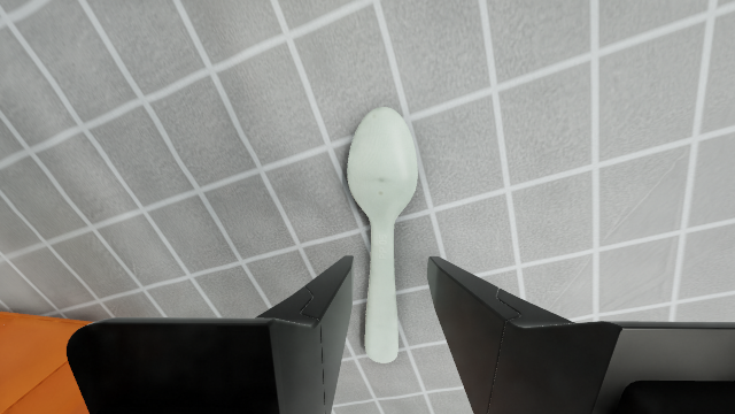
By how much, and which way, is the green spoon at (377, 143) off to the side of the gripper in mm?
left: 6

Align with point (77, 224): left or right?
left

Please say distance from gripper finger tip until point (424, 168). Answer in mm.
51

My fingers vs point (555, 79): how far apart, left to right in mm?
right: 69

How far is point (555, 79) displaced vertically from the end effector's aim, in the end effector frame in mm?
up: 78

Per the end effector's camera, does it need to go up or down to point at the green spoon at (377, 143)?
up

